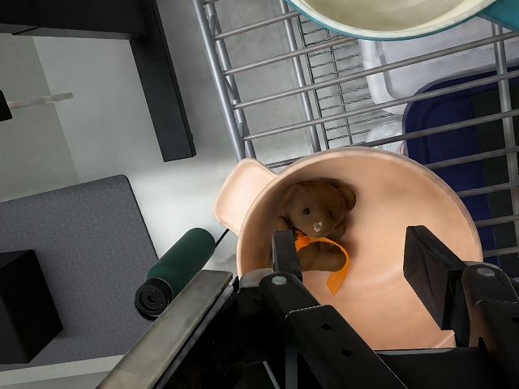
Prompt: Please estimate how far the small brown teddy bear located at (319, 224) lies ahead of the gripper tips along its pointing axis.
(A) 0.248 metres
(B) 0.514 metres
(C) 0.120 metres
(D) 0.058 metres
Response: D

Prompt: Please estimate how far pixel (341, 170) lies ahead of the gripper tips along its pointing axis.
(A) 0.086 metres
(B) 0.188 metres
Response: A

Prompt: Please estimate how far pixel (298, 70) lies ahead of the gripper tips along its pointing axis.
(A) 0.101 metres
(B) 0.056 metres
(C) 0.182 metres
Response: A

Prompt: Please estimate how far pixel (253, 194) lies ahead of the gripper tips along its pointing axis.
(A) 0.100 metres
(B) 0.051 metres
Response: B

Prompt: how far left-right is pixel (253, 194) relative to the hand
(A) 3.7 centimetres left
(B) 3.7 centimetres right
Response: A

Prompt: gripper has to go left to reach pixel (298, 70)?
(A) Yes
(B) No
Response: A

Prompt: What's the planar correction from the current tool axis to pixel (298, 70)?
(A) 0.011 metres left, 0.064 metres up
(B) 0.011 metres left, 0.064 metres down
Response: A

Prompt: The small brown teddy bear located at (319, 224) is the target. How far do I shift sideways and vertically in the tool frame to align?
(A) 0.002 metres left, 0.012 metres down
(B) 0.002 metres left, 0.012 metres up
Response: A

